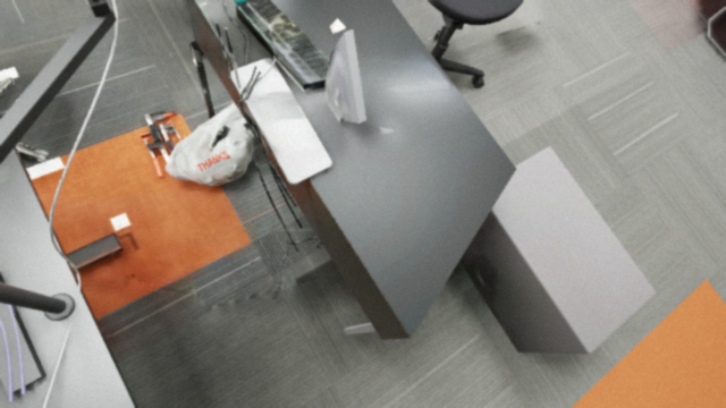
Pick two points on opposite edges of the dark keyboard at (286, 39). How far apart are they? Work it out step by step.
True size ≈ 9.4 cm
Edge pixels: (271, 54), (299, 29)
Apparent size = sqrt((299 - 271)^2 + (54 - 29)^2) = 38 px
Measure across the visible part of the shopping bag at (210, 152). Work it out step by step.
True size ≈ 21.9 cm
Edge pixels: (195, 129), (230, 181)
Apparent size = sqrt((230 - 195)^2 + (181 - 129)^2) = 63 px
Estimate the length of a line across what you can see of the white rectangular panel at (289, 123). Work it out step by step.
True size ≈ 11.1 cm
Edge pixels: (264, 138), (305, 114)
Apparent size = sqrt((305 - 264)^2 + (138 - 114)^2) = 48 px
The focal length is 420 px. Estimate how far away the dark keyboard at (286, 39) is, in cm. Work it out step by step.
Depth = focal length * true size / apparent size = 420 * 9.4 / 38 = 103.9 cm
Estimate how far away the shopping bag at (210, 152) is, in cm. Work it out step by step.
Depth = focal length * true size / apparent size = 420 * 21.9 / 63 = 146.0 cm
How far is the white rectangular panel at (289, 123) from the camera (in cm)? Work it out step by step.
Depth = focal length * true size / apparent size = 420 * 11.1 / 48 = 97.1 cm
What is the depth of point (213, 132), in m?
1.471
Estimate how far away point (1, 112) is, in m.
1.537
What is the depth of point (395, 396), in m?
1.544
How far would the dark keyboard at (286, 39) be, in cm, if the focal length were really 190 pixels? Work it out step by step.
Depth = focal length * true size / apparent size = 190 * 9.4 / 38 = 47.0 cm
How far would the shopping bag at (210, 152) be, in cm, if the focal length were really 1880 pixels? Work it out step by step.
Depth = focal length * true size / apparent size = 1880 * 21.9 / 63 = 653.5 cm
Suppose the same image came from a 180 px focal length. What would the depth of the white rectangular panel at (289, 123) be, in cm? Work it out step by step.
Depth = focal length * true size / apparent size = 180 * 11.1 / 48 = 41.6 cm
